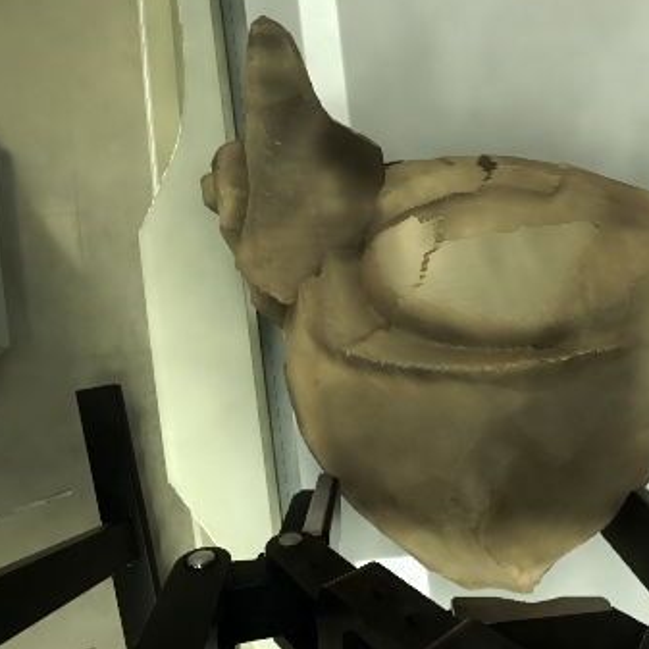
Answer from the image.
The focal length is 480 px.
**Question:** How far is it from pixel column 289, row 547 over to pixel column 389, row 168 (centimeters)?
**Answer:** 11.0 centimeters

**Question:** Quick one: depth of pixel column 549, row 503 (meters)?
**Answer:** 0.115 meters

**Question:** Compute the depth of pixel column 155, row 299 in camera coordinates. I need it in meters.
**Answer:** 0.194 meters

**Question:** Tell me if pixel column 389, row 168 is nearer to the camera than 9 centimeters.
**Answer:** no

